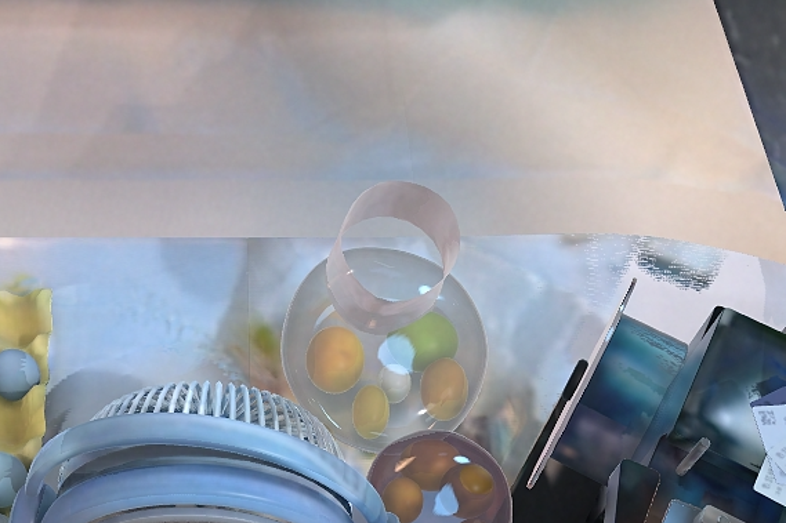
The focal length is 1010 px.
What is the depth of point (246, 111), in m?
2.149
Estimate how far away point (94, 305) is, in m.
0.943
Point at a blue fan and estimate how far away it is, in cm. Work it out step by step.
Location: (301, 520)
Endpoints: (9, 514), (390, 512)
Span in the image = sqrt((390 - 9)^2 + (514 - 512)^2) = 381 px
True span ≈ 25.0 cm
Distance = focal length * true span / span in the image = 1010 * 25.0 / 381 = 66.3 cm
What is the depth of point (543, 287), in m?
0.985
